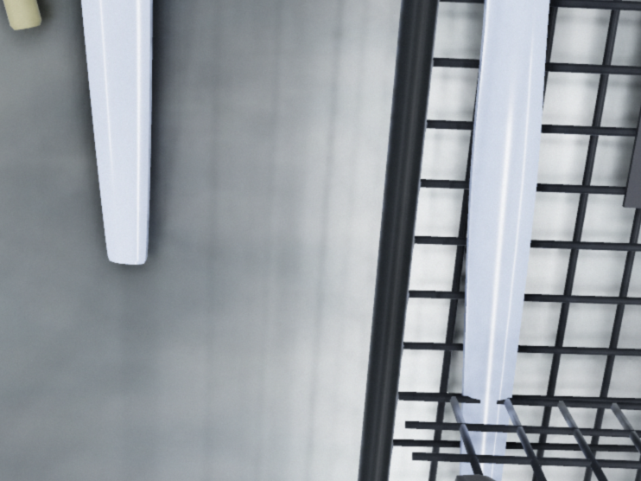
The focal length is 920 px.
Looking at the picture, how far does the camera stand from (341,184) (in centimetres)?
15.1

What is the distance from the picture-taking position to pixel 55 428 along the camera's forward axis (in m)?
0.164

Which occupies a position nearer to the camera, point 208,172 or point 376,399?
point 376,399

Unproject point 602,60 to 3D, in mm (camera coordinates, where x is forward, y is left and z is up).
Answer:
(145, -44, 28)

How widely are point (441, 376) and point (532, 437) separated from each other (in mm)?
23

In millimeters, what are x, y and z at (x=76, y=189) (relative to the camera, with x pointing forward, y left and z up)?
(150, 40, 8)

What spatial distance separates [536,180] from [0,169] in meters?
0.086

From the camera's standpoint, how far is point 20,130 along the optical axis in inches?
5.75

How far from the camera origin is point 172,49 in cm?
14.3

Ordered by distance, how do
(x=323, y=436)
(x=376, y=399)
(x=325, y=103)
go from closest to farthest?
(x=376, y=399) < (x=325, y=103) < (x=323, y=436)

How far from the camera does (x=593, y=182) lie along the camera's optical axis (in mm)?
152

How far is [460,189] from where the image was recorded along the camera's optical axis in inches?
5.97

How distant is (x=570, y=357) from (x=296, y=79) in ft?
0.227

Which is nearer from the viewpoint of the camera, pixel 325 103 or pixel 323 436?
pixel 325 103

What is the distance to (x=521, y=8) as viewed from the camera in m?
0.134

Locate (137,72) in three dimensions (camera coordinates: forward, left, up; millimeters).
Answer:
(136, 27, 25)

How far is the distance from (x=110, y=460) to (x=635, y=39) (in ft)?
0.379

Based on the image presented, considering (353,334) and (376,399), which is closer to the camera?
(376,399)

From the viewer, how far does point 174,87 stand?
14.5 centimetres

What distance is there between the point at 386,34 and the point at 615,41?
36 mm

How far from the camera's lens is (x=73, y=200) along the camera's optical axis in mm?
150

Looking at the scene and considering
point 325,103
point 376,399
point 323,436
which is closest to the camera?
point 376,399
